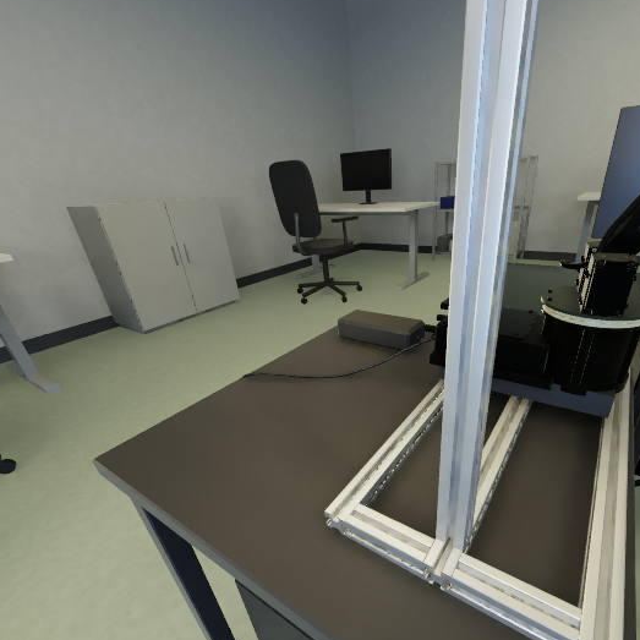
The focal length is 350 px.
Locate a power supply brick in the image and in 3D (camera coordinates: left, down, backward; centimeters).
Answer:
[386, 335], at (-10.7, 3.0, -54.9)

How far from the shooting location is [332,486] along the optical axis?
29.9 cm

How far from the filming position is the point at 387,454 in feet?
1.019

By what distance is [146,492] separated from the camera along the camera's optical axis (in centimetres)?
32.8

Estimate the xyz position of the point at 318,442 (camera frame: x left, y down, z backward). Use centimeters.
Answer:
(0.0, 13.2, -36.0)

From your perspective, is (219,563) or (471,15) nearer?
(471,15)

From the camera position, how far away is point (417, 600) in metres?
0.195

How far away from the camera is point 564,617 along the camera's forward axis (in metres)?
0.158

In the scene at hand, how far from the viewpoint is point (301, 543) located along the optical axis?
0.250m

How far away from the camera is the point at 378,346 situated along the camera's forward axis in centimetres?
56.7

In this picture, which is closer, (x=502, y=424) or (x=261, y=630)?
(x=502, y=424)

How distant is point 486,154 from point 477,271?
1.74 inches

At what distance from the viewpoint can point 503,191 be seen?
134 millimetres

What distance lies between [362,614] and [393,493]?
0.100 meters

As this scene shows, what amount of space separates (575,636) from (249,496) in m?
0.252

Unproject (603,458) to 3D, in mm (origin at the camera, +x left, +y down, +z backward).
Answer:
(-241, 117, -253)

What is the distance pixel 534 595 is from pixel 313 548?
15.0cm
